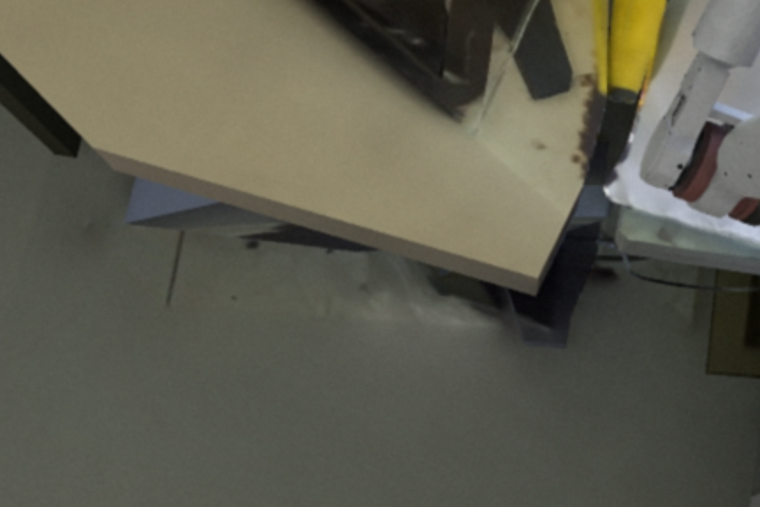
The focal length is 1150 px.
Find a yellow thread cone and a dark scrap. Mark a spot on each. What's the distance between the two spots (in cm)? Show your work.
Yellow thread cone: pixel (623, 67), depth ≈ 119.7 cm
Dark scrap: pixel (548, 62), depth ≈ 121.7 cm
Gap across the image ≈ 7.3 cm
Depth gap = 121.7 − 119.7 = 2.0 cm
Total distance = √(gap across the image² + depth gap²) = √(7.3² + 2.0²) = 7.6 cm
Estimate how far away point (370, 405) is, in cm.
191.5
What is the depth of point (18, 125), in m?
2.230
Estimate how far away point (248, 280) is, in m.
2.028
